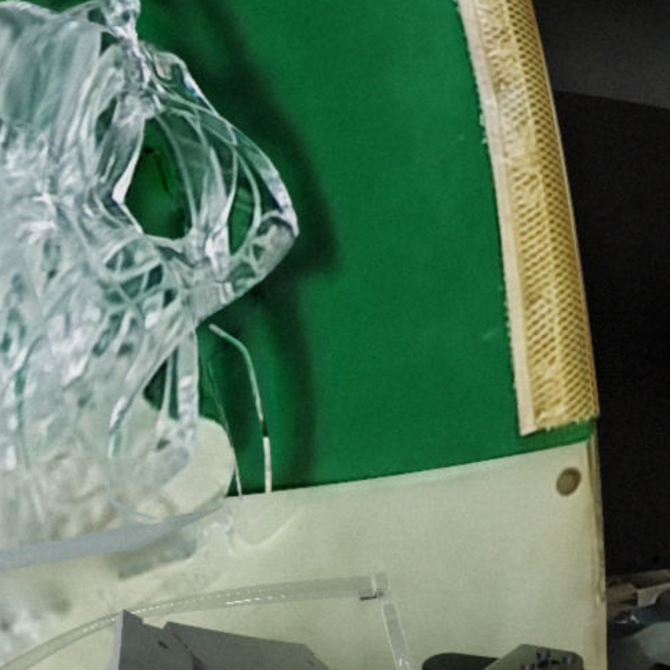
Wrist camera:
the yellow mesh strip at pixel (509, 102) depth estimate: 22 cm.
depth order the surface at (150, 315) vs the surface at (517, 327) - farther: The surface at (517, 327).
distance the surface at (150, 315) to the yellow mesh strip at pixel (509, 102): 15 cm.
